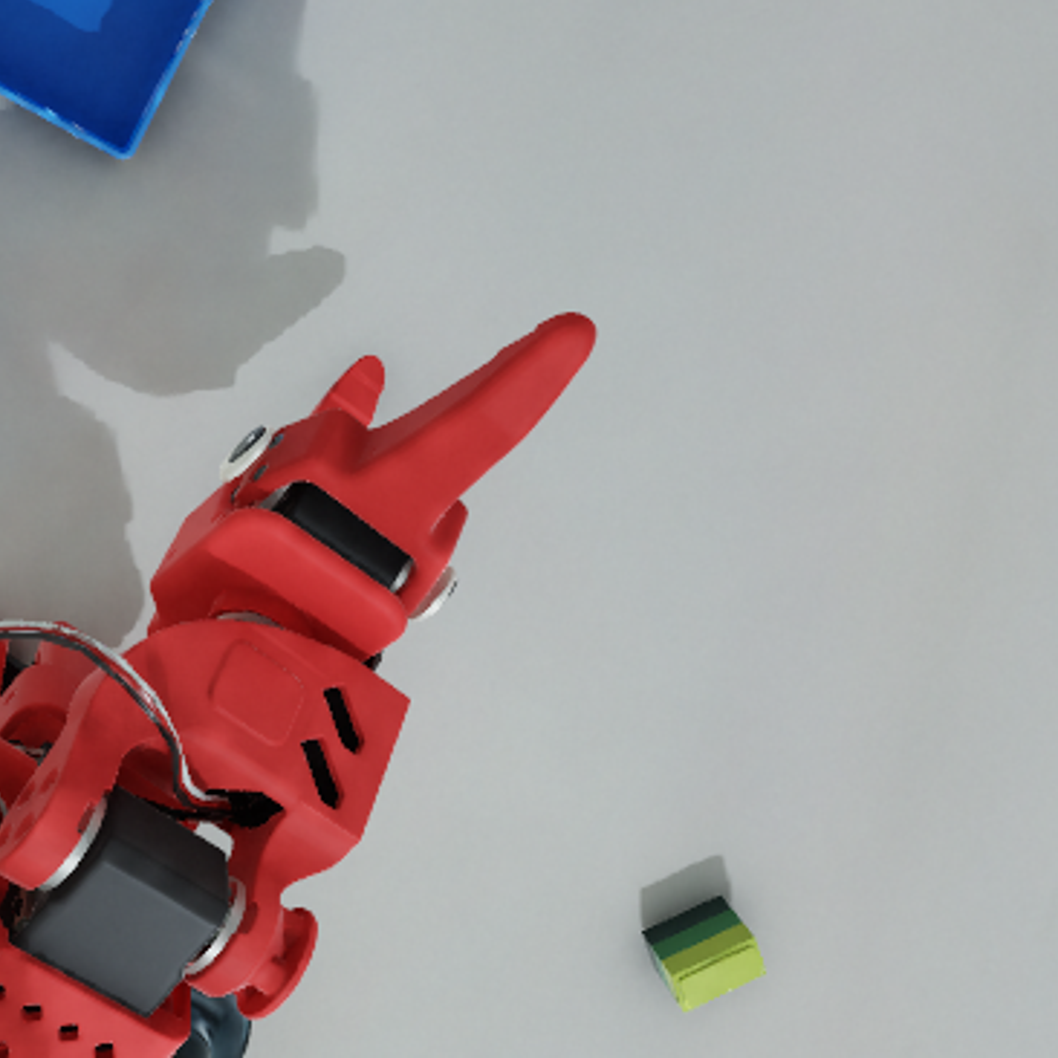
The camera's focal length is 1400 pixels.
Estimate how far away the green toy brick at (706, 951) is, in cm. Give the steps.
True size ≈ 3.5 cm
Opposite edges: (659, 975), (748, 931)
Apparent size = √((748 - 659)² + (975 - 931)²) = 99 px
Depth = focal length · true size / apparent size = 1400 · 3.5 / 99 = 49.5 cm
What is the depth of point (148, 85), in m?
0.390
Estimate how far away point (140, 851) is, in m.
0.263
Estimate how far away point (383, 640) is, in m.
0.313
